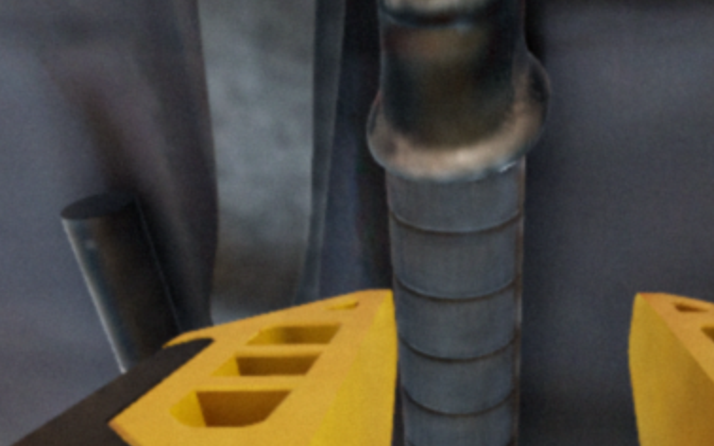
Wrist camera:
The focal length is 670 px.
Which is closer to where the photo was taken from, pixel (297, 367) or pixel (509, 420)? Answer: Pixel (297, 367), by the look of it.
Roughly how far is pixel (595, 420) from pixel (297, 367) in the actual scene? Answer: Straight line: 9.5 cm.
From the camera's point of view, is pixel (312, 426) or pixel (327, 163) farther away? Answer: My answer is pixel (327, 163).
Determine whether pixel (265, 42) is located at a distance greater than 9 cm from the camera. Answer yes or no. Answer: Yes.
Is the gap between the camera and pixel (40, 208) smaller than 10 cm? Answer yes or no. Answer: No.
Find the depth of pixel (595, 420). Answer: Pixel (595, 420) sits about 15.0 cm away.
In the actual world, pixel (40, 208) is how far from pixel (265, 42)? Answer: Looks like 9.3 cm.
